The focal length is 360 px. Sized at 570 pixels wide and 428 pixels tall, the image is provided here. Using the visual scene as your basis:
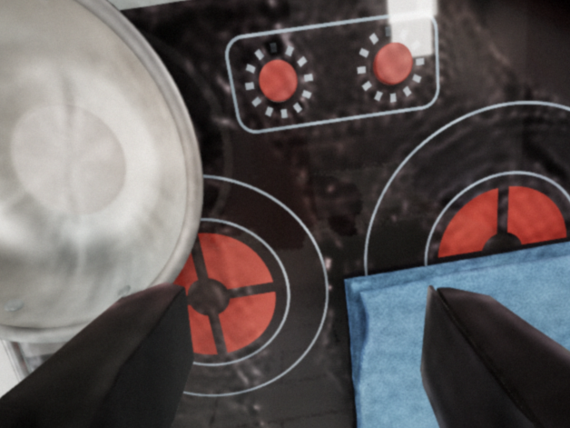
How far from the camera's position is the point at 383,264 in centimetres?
13.3

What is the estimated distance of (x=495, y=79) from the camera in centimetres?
11.8

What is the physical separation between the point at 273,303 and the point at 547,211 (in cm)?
10.9

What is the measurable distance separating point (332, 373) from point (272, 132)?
0.10 m

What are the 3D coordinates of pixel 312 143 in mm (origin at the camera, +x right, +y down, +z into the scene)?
(10, -23, 123)

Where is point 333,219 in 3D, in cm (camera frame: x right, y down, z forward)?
(1.8, 0.3, 12.9)

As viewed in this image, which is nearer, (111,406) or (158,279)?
(111,406)

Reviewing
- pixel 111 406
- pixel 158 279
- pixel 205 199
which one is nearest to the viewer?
pixel 111 406

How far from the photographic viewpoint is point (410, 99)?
119 mm

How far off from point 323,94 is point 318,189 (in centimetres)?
3.1

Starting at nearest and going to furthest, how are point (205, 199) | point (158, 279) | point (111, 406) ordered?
point (111, 406), point (158, 279), point (205, 199)

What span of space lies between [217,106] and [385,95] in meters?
0.06

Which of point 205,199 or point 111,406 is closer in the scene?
point 111,406

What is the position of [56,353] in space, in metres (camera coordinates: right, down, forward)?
(-0.035, 0.022, 0.056)

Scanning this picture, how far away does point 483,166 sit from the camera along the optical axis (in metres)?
0.12

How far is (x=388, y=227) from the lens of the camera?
12.9 cm

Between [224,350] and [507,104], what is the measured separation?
5.39 inches

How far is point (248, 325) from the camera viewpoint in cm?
13.8

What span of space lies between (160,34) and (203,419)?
146 mm

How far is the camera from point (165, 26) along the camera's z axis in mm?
115

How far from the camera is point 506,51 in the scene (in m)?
0.12

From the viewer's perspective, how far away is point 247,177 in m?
0.12
